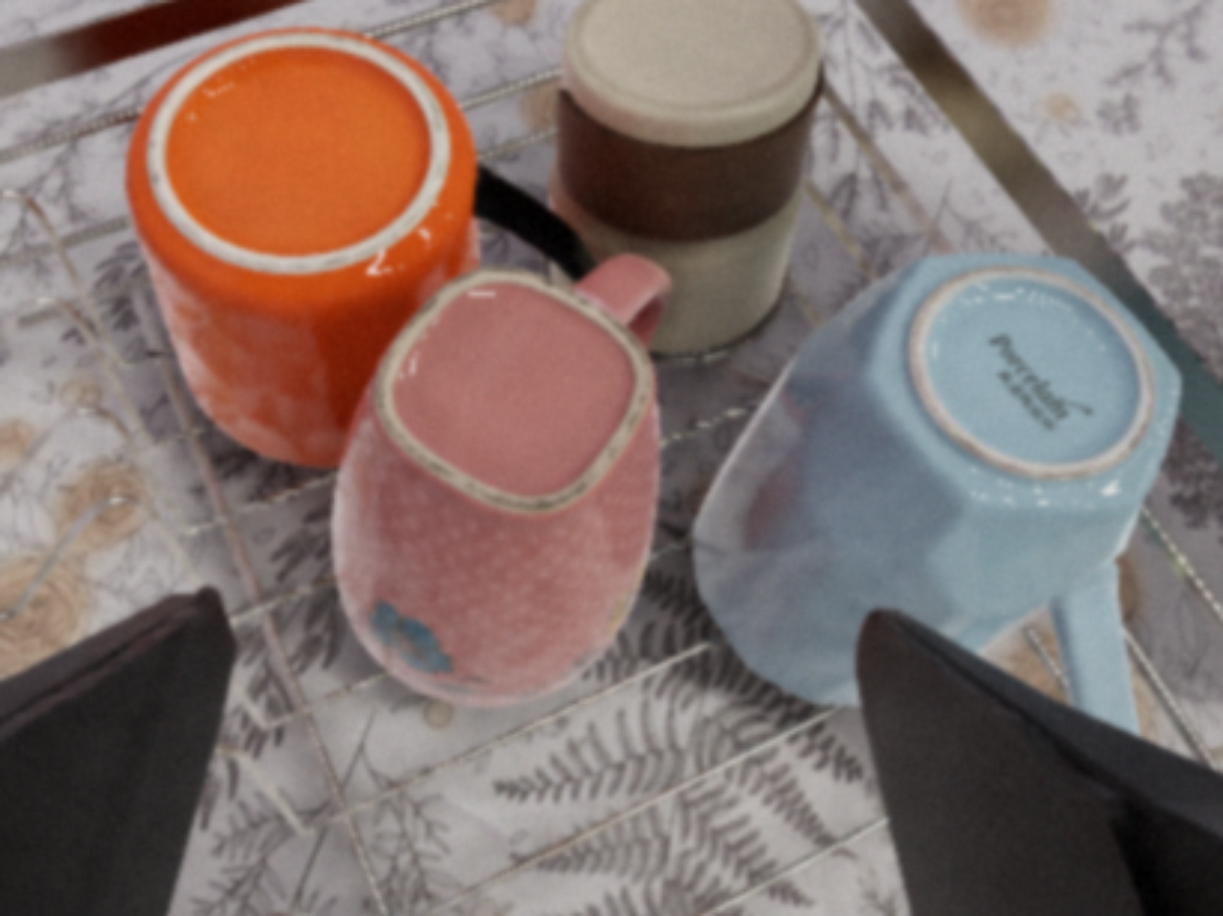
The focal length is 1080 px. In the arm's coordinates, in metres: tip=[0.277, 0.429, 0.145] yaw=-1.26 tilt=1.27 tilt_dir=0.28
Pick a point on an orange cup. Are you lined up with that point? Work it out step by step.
Orange cup: pixel (320, 240)
Where the gripper would land if lowered vertically: (489, 776)
Gap right in the image ≈ -0.044 m
Gap up in the image ≈ 0.101 m
Image right, in the arm's axes = (cos(yaw), sin(yaw)) = (cos(-1.26), sin(-1.26)) = (0.306, -0.952)
Image up, in the arm's axes = (-sin(yaw), cos(yaw)) = (0.952, 0.306)
Move = gap right × image right + gap up × image up = -0.044 × (0.306, -0.952) + 0.101 × (0.952, 0.306) = (0.083, 0.073) m
Goal = tip + move = (0.277, 0.429) + (0.083, 0.073) = (0.360, 0.502) m
Length of the move = √(0.083² + 0.073²) = 0.111 m
Lined up (within 0.02 m)? 0.111 ≥ 0.02, so no
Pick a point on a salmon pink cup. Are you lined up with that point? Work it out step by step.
Salmon pink cup: pixel (538, 526)
Where the gripper would land if lowered vertically: (489, 776)
Gap right in the image ≈ 0.004 m
Gap up in the image ≈ 0.027 m
Image right, in the arm's axes = (cos(yaw), sin(yaw)) = (cos(-1.26), sin(-1.26)) = (0.306, -0.952)
Image up, in the arm's axes = (-sin(yaw), cos(yaw)) = (0.952, 0.306)
Move = gap right × image right + gap up × image up = 0.004 × (0.306, -0.952) + 0.027 × (0.952, 0.306) = (0.027, 0.004) m
Goal = tip + move = (0.277, 0.429) + (0.027, 0.004) = (0.304, 0.433) m
Length of the move = √(0.027² + 0.004²) = 0.027 m
Lined up (within 0.02 m)? 0.027 ≥ 0.02, so no
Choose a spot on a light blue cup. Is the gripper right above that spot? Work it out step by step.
Light blue cup: pixel (1039, 404)
Where the gripper would land if lowered vertically: (489, 776)
Gap right in the image ≈ 0.099 m
Gap up in the image ≈ 0.052 m
Image right, in the arm's axes = (cos(yaw), sin(yaw)) = (cos(-1.26), sin(-1.26)) = (0.306, -0.952)
Image up, in the arm's axes = (-sin(yaw), cos(yaw)) = (0.952, 0.306)
Move = gap right × image right + gap up × image up = 0.099 × (0.306, -0.952) + 0.052 × (0.952, 0.306) = (0.080, -0.078) m
Goal = tip + move = (0.277, 0.429) + (0.080, -0.078) = (0.357, 0.351) m
Length of the move = √(0.080² + (-0.078)²) = 0.112 m
Lined up (within 0.02 m)? 0.112 ≥ 0.02, so no
